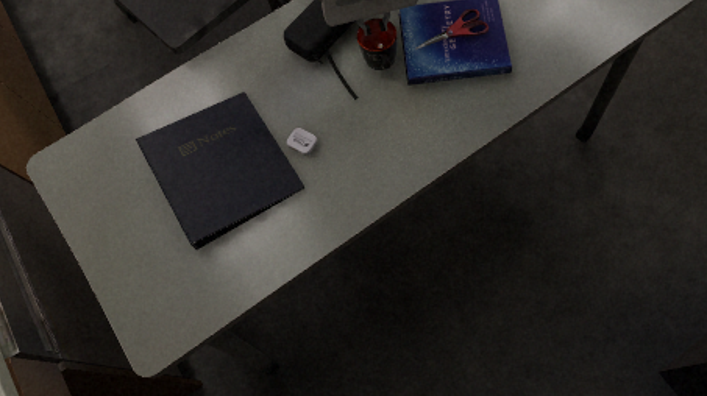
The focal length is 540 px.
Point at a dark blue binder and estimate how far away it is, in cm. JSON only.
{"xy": [242, 158], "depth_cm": 117.1}
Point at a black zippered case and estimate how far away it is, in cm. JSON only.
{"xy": [300, 39], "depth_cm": 122.2}
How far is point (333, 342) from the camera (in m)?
1.768
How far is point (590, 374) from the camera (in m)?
1.685
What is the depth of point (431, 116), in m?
1.198
